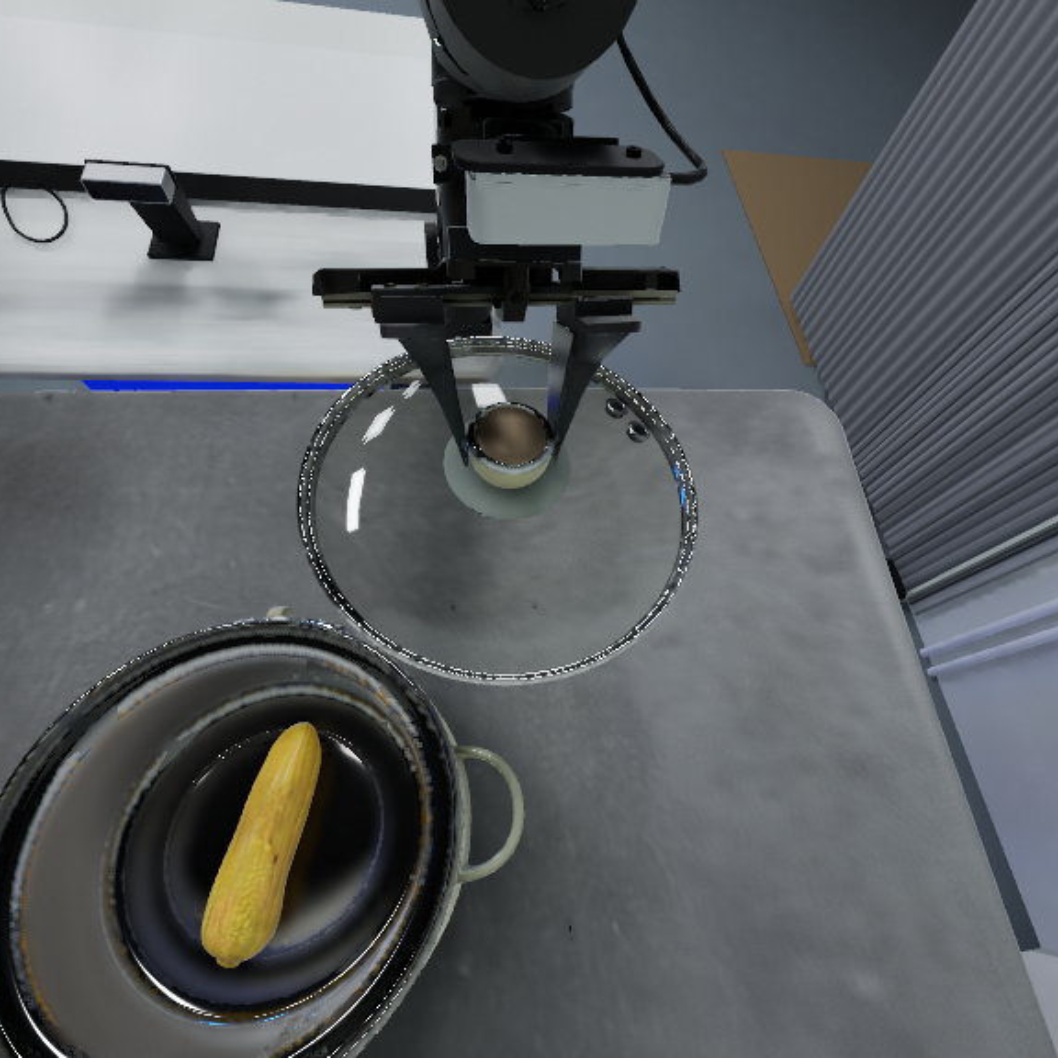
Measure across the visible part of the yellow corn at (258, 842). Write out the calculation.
True span ≈ 3.7 cm
Opposite edges: (233, 834), (293, 854)
Span in the image = sqrt((293 - 233)^2 + (854 - 834)^2) = 63 px
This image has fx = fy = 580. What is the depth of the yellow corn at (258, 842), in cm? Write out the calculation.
Distance from the camera = focal length * true span / span in the image = 580 * 3.7 / 63 = 34.1 cm
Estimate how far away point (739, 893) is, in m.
0.45
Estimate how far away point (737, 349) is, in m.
1.79
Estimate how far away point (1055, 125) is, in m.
1.07
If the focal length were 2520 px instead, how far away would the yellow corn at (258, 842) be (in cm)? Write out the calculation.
Distance from the camera = focal length * true span / span in the image = 2520 * 3.7 / 63 = 148.0 cm
